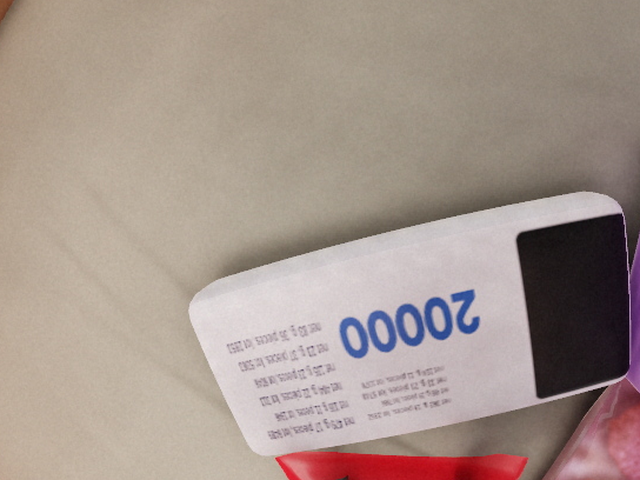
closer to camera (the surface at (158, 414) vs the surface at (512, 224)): surface at (512, 224)
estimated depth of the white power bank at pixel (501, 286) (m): 0.11
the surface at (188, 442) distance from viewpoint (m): 0.18
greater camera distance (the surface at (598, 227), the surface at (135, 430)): surface at (135, 430)
